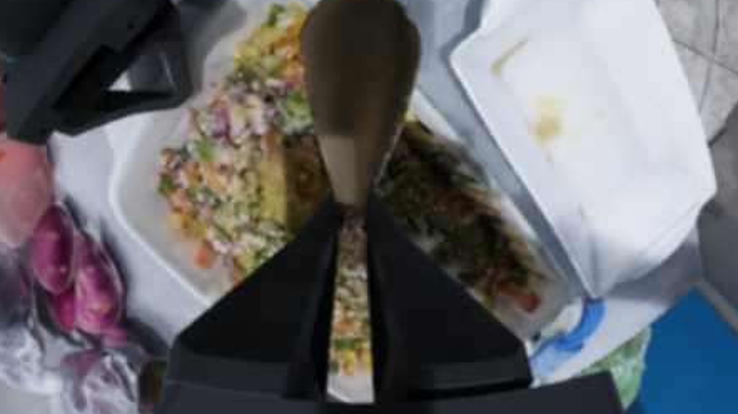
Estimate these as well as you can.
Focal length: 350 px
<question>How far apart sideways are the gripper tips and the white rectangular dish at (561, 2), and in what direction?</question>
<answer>right 11.6 cm</answer>
